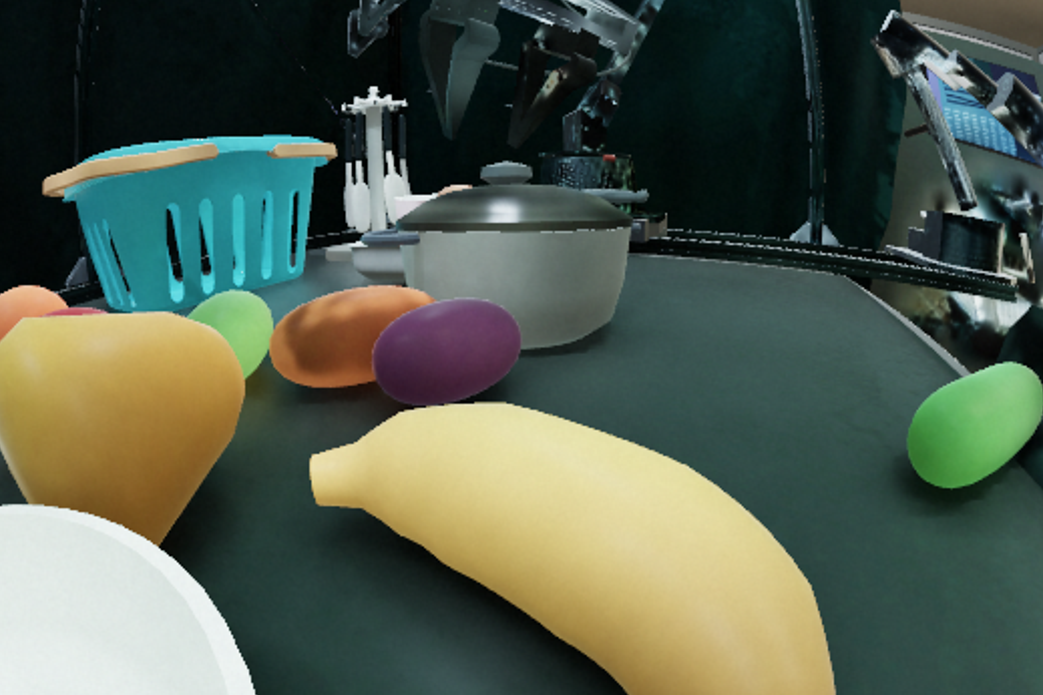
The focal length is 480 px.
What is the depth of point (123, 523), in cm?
6.1
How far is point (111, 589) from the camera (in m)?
0.047
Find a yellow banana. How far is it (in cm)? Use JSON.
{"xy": [453, 481], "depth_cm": 7.1}
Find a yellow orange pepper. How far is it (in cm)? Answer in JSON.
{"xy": [117, 426], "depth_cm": 6.2}
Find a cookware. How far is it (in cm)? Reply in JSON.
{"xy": [555, 207], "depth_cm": 18.6}
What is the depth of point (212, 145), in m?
0.297
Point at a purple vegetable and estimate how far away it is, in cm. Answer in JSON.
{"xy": [465, 350], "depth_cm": 14.4}
